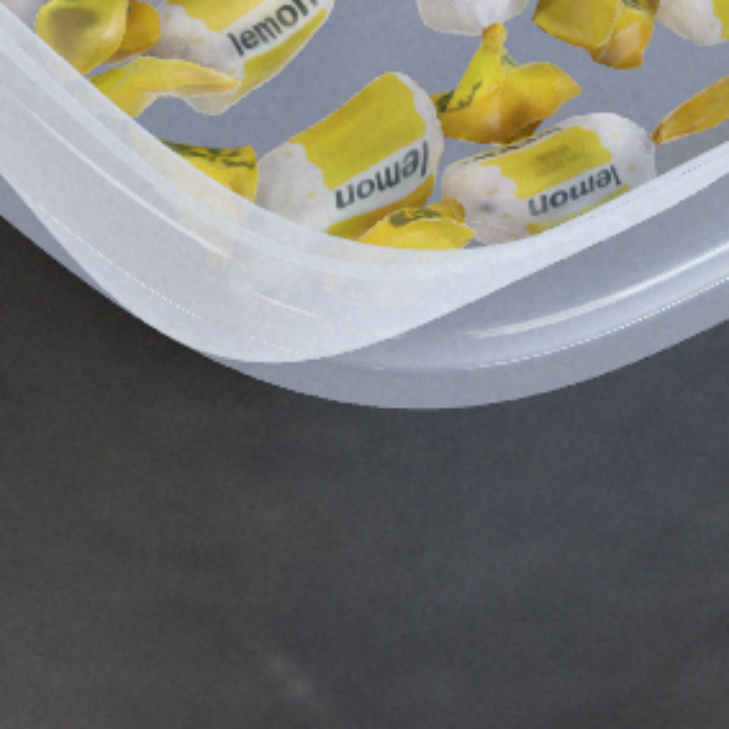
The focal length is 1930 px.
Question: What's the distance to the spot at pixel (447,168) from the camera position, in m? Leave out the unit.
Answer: 0.237

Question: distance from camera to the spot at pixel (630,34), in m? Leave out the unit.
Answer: 0.247

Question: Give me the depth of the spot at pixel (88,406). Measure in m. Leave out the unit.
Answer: 0.228

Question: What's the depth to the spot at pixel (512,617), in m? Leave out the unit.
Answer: 0.225

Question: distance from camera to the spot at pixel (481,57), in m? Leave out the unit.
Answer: 0.242

